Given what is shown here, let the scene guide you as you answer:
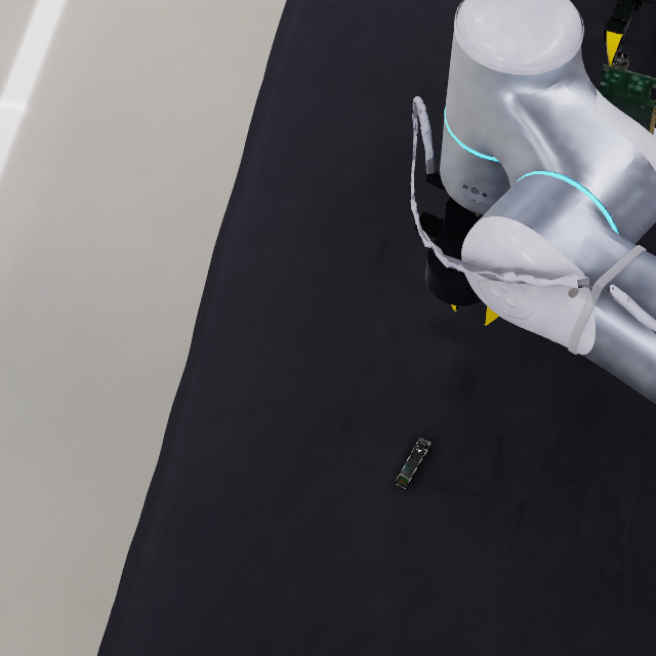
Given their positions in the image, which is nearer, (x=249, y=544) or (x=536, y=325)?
(x=536, y=325)

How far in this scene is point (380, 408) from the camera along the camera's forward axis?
1.55 meters

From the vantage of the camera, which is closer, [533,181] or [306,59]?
[533,181]

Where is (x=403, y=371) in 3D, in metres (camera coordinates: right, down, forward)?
(0.081, 0.047, 1.571)

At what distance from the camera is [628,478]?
1.50m

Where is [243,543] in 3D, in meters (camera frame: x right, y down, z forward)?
(-0.088, 0.224, 1.506)

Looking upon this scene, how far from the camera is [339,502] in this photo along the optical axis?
1515 mm

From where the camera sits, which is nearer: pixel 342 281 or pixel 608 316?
pixel 608 316

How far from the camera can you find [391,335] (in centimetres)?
159.0

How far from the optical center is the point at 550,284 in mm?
1038

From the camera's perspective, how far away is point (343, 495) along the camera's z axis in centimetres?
151.8

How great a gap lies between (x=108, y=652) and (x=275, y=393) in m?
0.32

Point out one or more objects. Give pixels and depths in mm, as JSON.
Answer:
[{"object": "silver optical module", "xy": [419, 451], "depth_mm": 1521}]

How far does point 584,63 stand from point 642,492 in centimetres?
53.2

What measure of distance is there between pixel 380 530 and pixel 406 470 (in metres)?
0.07

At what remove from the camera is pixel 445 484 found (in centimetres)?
151.2

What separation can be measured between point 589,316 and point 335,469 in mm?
535

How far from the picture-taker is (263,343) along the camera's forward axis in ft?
5.25
